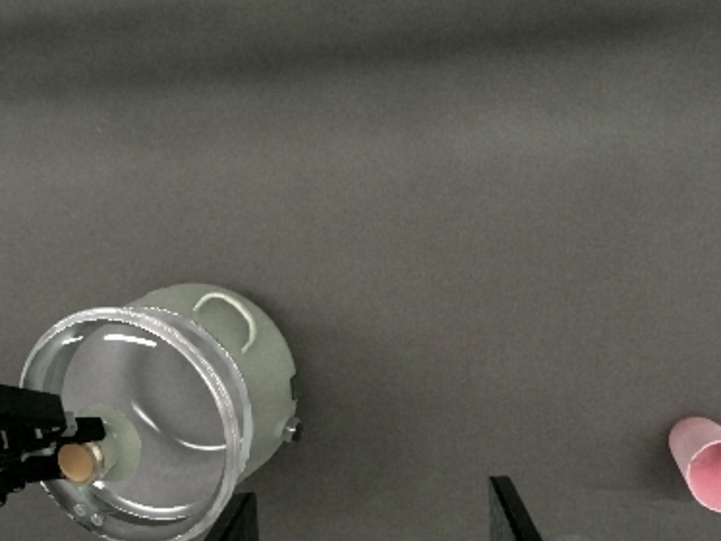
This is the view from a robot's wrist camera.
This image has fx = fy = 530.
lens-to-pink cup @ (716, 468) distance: 55.8 centimeters
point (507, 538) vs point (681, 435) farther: Point (681, 435)
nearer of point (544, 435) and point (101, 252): Point (544, 435)
